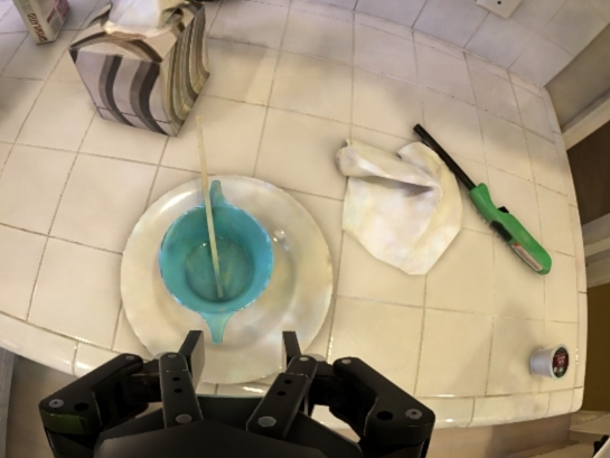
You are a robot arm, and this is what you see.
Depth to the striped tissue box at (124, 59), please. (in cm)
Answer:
26.3 centimetres
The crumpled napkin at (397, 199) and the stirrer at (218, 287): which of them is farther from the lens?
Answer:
the crumpled napkin
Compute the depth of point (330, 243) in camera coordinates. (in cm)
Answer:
38.7 centimetres
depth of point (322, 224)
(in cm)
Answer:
39.2 centimetres
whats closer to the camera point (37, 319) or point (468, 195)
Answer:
point (37, 319)
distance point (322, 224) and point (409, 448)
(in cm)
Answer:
30.6 centimetres
